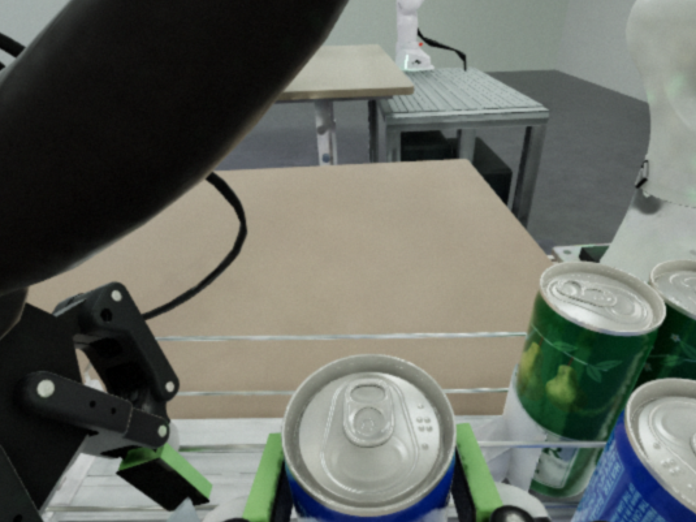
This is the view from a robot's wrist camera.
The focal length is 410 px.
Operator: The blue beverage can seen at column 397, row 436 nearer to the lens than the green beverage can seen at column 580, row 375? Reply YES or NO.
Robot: YES
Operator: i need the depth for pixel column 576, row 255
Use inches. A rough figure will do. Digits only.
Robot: 27
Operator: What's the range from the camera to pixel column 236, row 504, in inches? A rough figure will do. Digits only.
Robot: 5
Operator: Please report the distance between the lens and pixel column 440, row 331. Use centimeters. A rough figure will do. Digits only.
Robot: 37
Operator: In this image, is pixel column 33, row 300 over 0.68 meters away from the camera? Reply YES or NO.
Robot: NO
